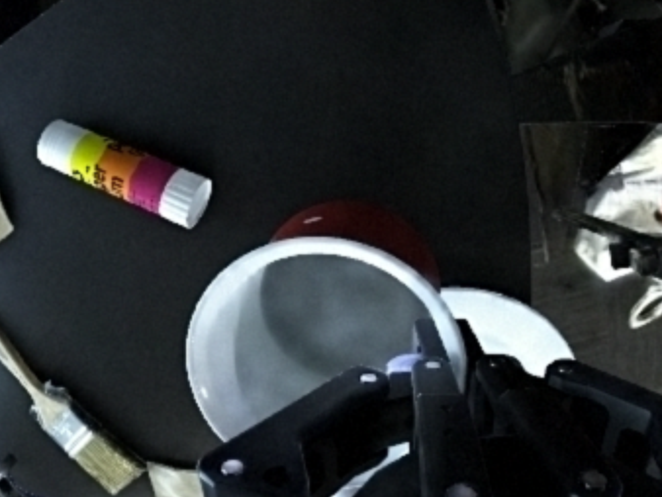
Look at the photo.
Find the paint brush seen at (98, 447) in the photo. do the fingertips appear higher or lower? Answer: Higher
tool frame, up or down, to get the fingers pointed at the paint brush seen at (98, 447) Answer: Down
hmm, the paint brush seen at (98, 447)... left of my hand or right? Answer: Left
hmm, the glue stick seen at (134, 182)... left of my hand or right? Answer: Left
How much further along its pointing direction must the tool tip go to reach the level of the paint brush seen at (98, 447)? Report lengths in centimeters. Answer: About 10.7 cm
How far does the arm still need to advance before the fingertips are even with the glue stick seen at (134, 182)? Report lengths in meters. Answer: About 0.079 m
